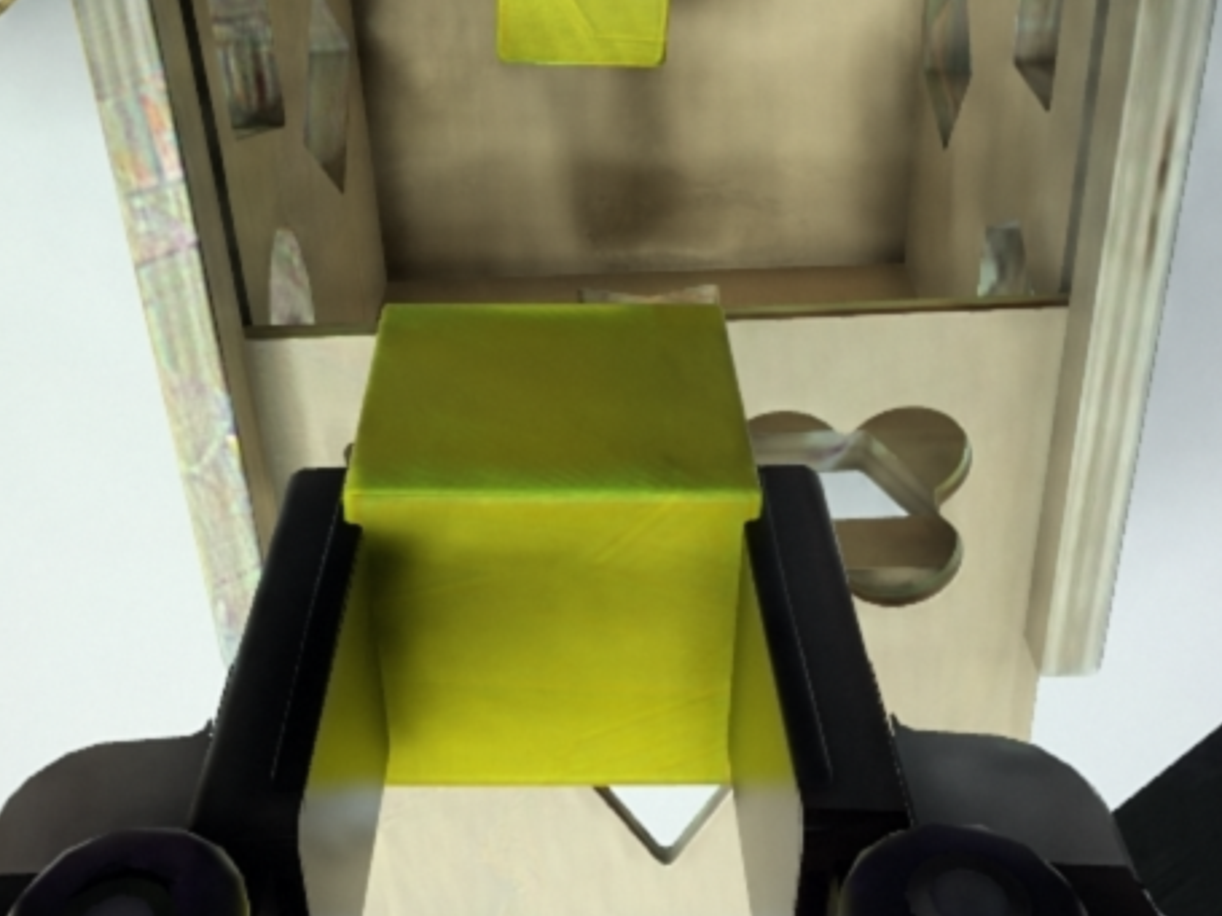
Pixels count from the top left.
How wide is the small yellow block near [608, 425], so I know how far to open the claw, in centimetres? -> Around 2.7 centimetres.
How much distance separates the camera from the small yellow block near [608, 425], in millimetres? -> Around 108 millimetres.
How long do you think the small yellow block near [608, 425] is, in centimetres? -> Around 3.9 centimetres.
